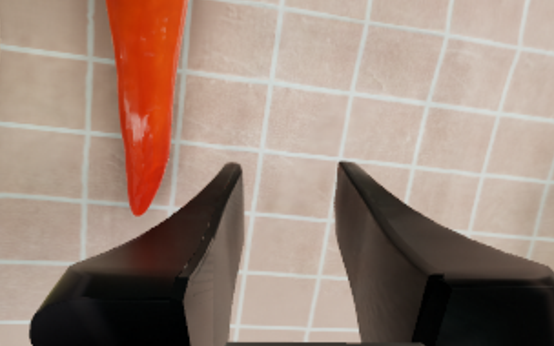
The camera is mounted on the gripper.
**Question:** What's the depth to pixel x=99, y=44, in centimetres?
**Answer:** about 16.8 centimetres

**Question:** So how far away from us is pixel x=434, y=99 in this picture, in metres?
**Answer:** about 0.199 metres

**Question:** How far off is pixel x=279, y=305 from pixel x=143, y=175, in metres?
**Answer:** about 0.124 metres

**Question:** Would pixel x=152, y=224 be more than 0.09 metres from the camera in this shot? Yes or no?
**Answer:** yes

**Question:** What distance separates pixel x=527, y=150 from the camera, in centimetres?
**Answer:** about 21.9 centimetres

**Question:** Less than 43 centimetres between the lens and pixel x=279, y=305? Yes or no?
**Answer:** yes

